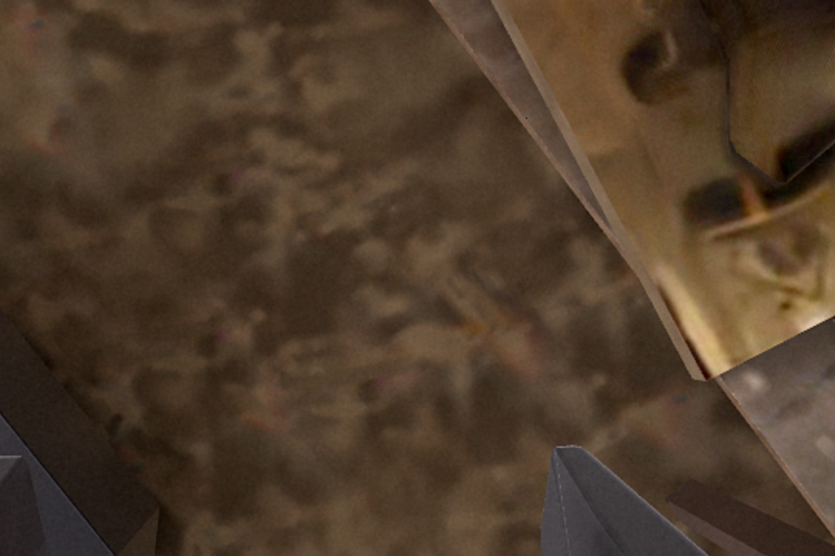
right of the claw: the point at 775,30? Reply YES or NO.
YES.
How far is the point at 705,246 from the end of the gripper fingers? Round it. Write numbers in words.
Twenty-four centimetres.
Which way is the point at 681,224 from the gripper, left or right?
Right.
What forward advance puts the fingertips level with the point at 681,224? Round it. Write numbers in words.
Nineteen centimetres.
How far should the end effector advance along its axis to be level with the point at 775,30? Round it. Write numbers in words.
Twenty-one centimetres.
